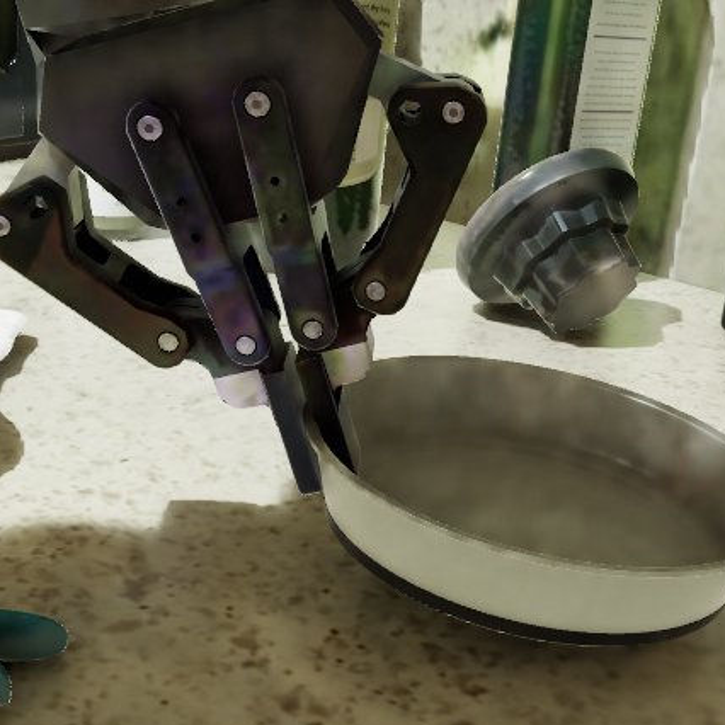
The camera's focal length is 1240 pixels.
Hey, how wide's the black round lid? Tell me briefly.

Roughly 87 millimeters.

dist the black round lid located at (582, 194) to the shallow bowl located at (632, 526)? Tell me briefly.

Just about 228 millimeters.

